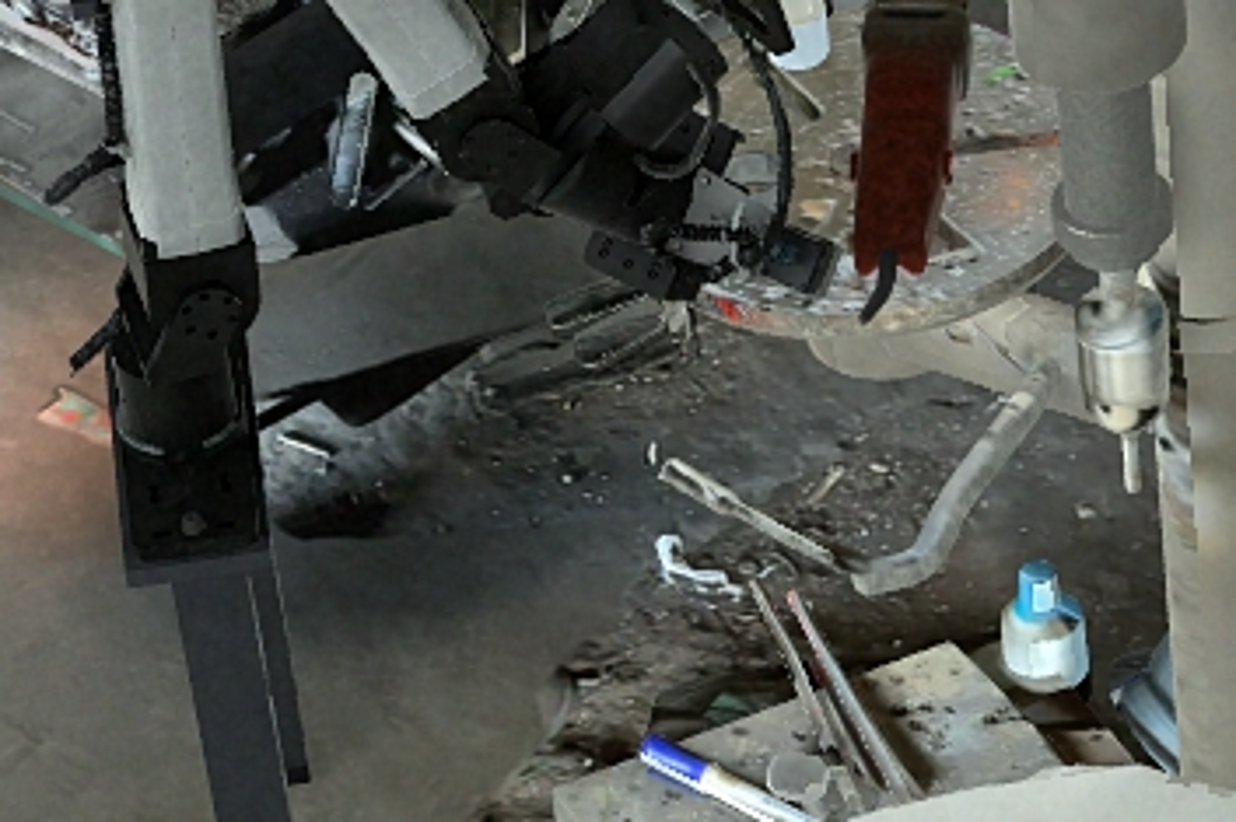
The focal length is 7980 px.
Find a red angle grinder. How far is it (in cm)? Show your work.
Location: (901, 187)
Edge pixels: (851, 157), (955, 165)
Apparent size = √((955 - 851)² + (165 - 157)²) = 104 px
Physical size ≈ 5.8 cm
Distance = focal length × physical size / apparent size = 7980 × 5.8 / 104 = 445.0 cm
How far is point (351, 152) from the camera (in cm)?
528.3
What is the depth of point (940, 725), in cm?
484.3
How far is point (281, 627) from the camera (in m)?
5.155
